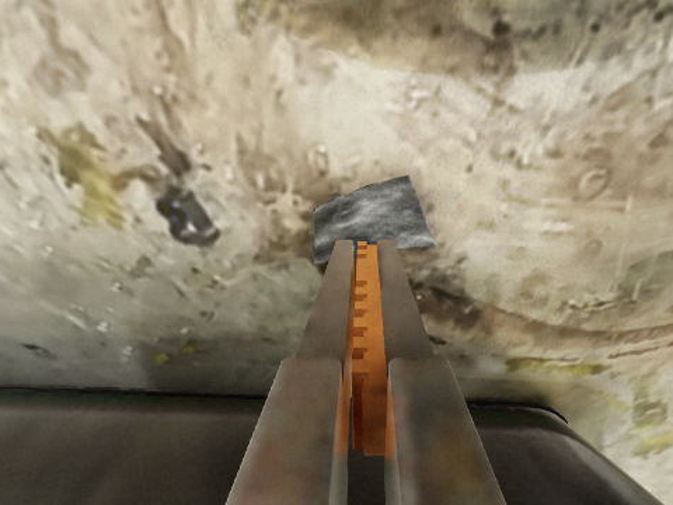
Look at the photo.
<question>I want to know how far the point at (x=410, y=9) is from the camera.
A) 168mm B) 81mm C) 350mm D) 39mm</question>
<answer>B</answer>
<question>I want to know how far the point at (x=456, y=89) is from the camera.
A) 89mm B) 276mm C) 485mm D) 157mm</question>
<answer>A</answer>
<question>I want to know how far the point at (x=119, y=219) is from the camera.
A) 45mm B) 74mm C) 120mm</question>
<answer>C</answer>
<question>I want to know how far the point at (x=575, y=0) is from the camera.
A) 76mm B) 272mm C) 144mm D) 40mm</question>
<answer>A</answer>
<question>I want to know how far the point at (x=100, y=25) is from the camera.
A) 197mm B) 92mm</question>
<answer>B</answer>
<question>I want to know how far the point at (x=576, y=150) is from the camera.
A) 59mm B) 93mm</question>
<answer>B</answer>
